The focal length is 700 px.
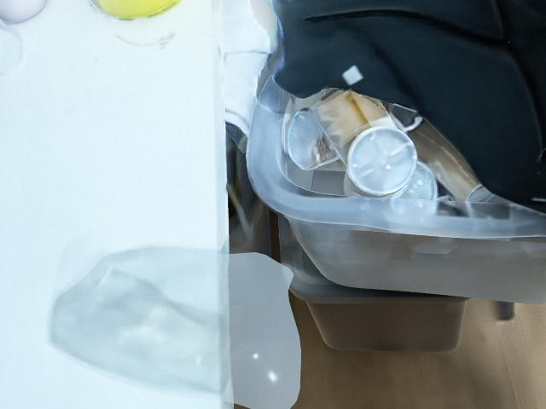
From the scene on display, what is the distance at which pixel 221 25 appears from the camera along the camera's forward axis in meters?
0.707

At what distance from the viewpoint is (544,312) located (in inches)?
46.23

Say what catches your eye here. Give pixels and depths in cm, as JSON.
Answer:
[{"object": "white round container", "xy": [377, 149], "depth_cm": 62.1}, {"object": "clear bag", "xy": [134, 303], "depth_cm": 52.2}]

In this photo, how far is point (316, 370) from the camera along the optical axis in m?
1.198

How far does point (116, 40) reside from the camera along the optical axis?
0.692 m

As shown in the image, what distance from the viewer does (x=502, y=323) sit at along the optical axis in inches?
46.39

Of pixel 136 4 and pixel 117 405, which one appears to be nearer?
pixel 117 405

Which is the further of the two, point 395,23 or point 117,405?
point 395,23

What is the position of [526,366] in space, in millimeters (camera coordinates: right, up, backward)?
(409, -262, -1137)

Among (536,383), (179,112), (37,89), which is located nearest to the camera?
(179,112)

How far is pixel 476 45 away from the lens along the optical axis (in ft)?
2.017

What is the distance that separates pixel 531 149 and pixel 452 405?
670 millimetres

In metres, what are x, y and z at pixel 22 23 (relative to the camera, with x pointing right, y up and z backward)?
(-0.259, 0.188, -0.730)

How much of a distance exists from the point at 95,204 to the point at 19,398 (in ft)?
0.549

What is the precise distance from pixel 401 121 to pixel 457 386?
63.7cm

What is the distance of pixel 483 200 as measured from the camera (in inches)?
26.01

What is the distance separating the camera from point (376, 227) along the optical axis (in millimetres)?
635

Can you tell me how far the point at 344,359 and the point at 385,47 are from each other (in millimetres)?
712
